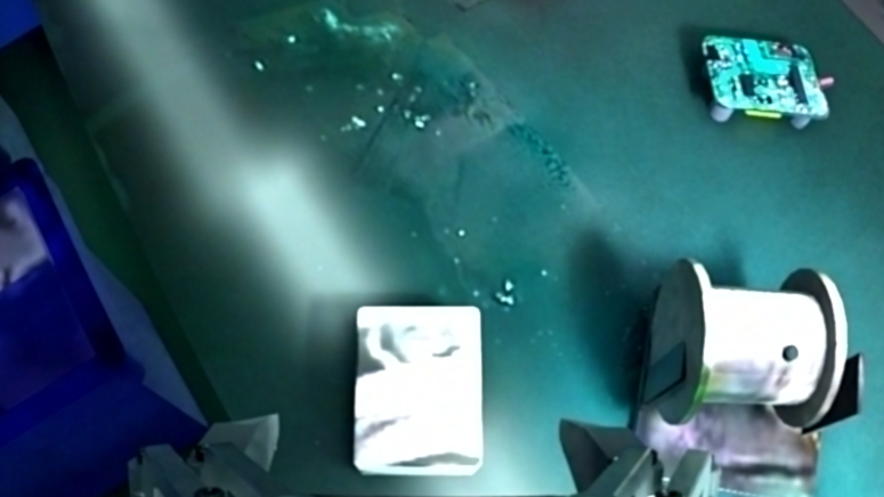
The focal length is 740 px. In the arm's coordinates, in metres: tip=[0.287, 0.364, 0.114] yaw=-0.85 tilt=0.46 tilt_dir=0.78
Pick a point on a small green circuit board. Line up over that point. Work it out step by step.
Small green circuit board: pixel (794, 90)
Going straight down, the gripper lands at: (416, 433)
Offset right in the image ~ 0.184 m
Offset up in the image ~ 0.156 m
Image right, in the arm's axes = (cos(yaw), sin(yaw)) = (cos(-0.85), sin(-0.85)) = (0.660, -0.751)
Image up, in the arm's axes = (-sin(yaw), cos(yaw)) = (0.751, 0.660)
Move = offset right * image right + offset up * image up = 0.184 * (0.660, -0.751) + 0.156 * (0.751, 0.660) = (0.239, -0.035) m
Goal = tip + move = (0.287, 0.364) + (0.239, -0.035) = (0.526, 0.329) m
Distance to move = sqrt(0.239**2 + (-0.035)**2) = 0.242 m
Already lined up (within 0.02 m)? 0.242 >= 0.02, so no
